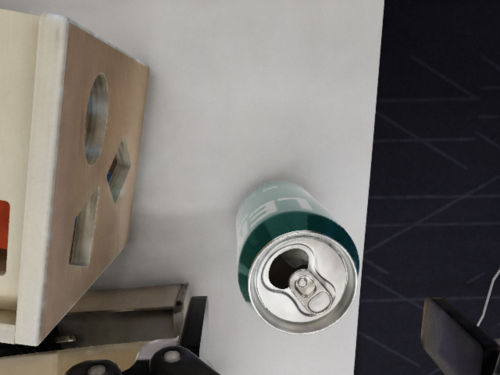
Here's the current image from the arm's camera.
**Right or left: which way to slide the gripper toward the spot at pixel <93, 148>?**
Confirmed: left.

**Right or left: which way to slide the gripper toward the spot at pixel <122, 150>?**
Confirmed: left.

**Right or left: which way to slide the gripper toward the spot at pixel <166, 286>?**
Confirmed: left.

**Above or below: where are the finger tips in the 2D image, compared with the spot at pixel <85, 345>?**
In the 2D image, the finger tips are above the spot at pixel <85, 345>.

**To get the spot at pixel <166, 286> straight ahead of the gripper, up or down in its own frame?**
Go down.

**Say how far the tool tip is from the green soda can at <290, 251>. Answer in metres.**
I'd put it at 0.039m.

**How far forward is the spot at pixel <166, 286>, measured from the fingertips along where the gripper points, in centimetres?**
The spot at pixel <166, 286> is 13.9cm ahead.

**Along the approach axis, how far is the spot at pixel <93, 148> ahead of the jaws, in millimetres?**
56mm ahead.

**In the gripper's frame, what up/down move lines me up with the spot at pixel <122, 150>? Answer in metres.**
Move 0.057m up.

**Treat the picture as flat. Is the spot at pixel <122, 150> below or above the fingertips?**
The spot at pixel <122, 150> appears above the fingertips in the picture.

